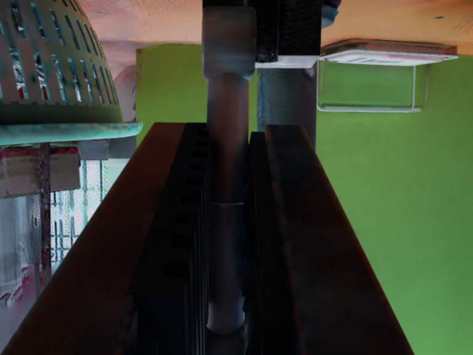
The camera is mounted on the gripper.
Looking at the image, is the light blue basket at x=28, y=119 situated on the gripper's left or right? Answer in JSON. Answer: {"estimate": "left"}
Estimate depth: the light blue basket at x=28, y=119. Answer in cm. A rough figure will do. Answer in JSON. Answer: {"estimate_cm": 19}
